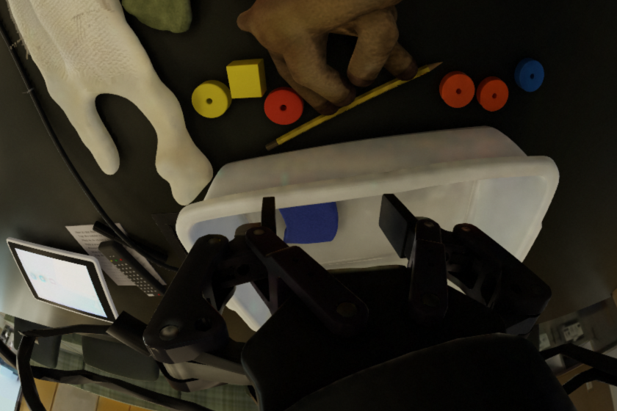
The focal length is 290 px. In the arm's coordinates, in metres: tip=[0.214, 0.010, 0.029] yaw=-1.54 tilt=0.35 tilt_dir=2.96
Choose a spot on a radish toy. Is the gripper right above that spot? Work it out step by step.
Radish toy: at (165, 2)
Going straight down, the gripper lands at: (319, 112)
Offset right in the picture ≈ -0.126 m
Offset up in the picture ≈ 0.109 m
Picture right, in the arm's axes = (cos(yaw), sin(yaw)) = (cos(-1.54), sin(-1.54)) = (0.031, -1.000)
Picture up, in the arm's axes = (-sin(yaw), cos(yaw)) = (1.000, 0.031)
Move = offset right · picture right + offset up · picture up = -0.126 · (0.031, -1.000) + 0.109 · (1.000, 0.031) = (0.105, 0.129) m
Goal = tip + move = (0.214, 0.010) + (0.105, 0.129) = (0.319, 0.139) m
Length of the move = √(0.105² + 0.129²) = 0.166 m
Lined up (within 0.02 m)? 0.166 ≥ 0.02, so no
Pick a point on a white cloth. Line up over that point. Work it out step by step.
White cloth: at (93, 47)
Going straight down, the gripper lands at: (319, 112)
Offset right in the picture ≈ -0.202 m
Offset up in the picture ≈ 0.084 m
Picture right, in the arm's axes = (cos(yaw), sin(yaw)) = (cos(-1.54), sin(-1.54)) = (0.031, -1.000)
Picture up, in the arm's axes = (-sin(yaw), cos(yaw)) = (1.000, 0.031)
Move = offset right · picture right + offset up · picture up = -0.202 · (0.031, -1.000) + 0.084 · (1.000, 0.031) = (0.078, 0.205) m
Goal = tip + move = (0.214, 0.010) + (0.078, 0.205) = (0.292, 0.215) m
Length of the move = √(0.078² + 0.205²) = 0.219 m
Lined up before the move (within 0.02 m)? 0.219 ≥ 0.02, so no
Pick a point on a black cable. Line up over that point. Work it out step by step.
Black cable: at (66, 159)
Going straight down, the gripper lands at: (319, 112)
Offset right in the picture ≈ -0.303 m
Offset up in the picture ≈ -0.043 m
Picture right, in the arm's axes = (cos(yaw), sin(yaw)) = (cos(-1.54), sin(-1.54)) = (0.031, -1.000)
Picture up, in the arm's axes = (-sin(yaw), cos(yaw)) = (1.000, 0.031)
Move = offset right · picture right + offset up · picture up = -0.303 · (0.031, -1.000) + (-0.043) · (1.000, 0.031) = (-0.052, 0.302) m
Goal = tip + move = (0.214, 0.010) + (-0.052, 0.302) = (0.162, 0.312) m
Length of the move = √((-0.052)² + 0.302²) = 0.306 m
Lined up before the move (within 0.02 m)? 0.306 ≥ 0.02, so no
